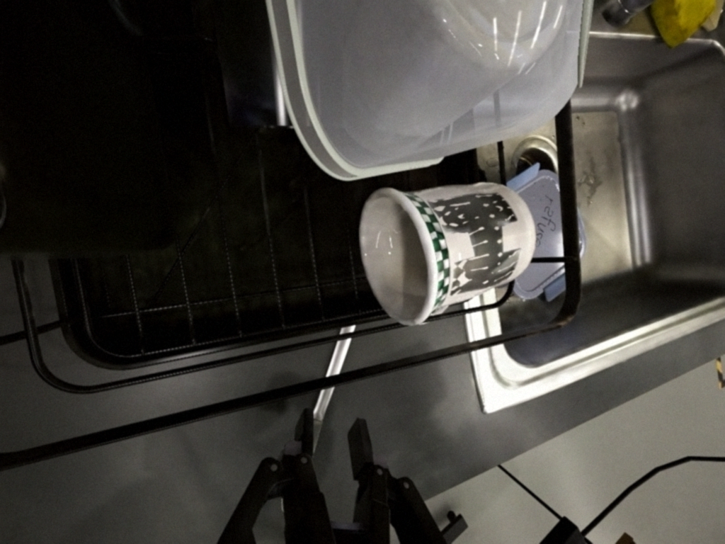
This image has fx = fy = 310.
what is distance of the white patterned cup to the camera 234 millimetres
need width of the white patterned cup 70 millimetres
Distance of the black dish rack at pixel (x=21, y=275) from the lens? 139 millimetres
